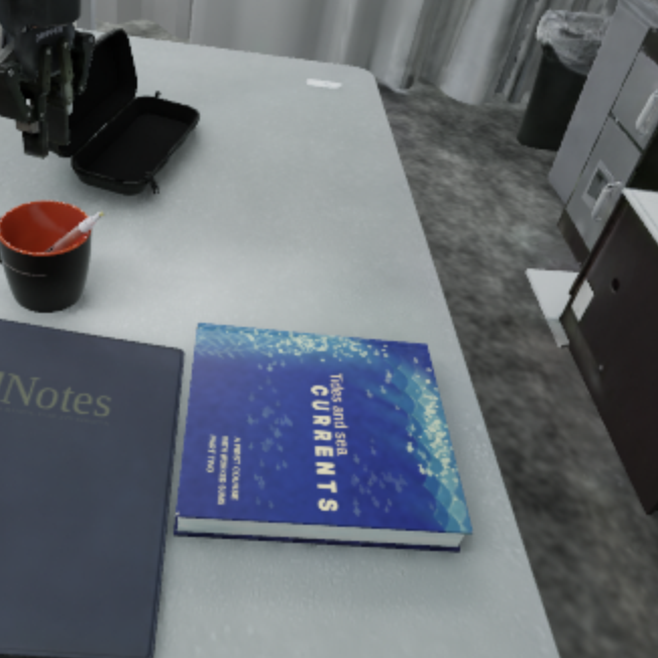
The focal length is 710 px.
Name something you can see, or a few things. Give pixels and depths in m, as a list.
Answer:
- black mug [51, 289]: 0.692 m

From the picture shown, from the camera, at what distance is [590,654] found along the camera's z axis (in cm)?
141.7

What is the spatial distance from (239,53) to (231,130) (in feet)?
0.964

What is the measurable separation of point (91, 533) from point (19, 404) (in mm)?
136

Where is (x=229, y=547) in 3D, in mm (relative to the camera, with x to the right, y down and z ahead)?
(-80, 170, 587)

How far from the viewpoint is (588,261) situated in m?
1.907

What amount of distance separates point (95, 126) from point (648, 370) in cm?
133.4

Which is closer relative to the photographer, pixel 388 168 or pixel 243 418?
pixel 243 418

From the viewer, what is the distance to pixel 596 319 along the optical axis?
74.60 inches

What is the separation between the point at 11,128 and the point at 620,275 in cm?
145.1

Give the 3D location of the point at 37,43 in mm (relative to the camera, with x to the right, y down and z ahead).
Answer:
(-251, -245, 574)

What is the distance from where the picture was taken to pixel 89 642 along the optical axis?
0.508 m

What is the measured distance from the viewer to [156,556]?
56.4 cm

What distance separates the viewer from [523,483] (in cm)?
166.4

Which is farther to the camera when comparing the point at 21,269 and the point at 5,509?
the point at 21,269

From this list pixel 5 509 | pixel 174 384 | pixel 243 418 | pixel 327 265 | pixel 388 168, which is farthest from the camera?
pixel 388 168

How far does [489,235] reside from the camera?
236.0cm

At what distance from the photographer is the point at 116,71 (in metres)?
1.000
